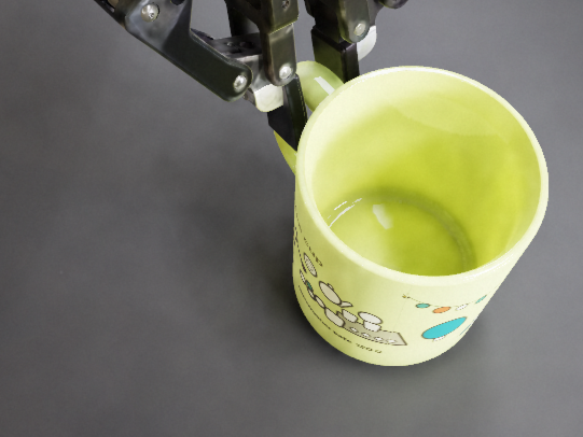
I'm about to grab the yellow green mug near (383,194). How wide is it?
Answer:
0.08 m
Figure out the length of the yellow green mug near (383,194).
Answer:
0.12 m
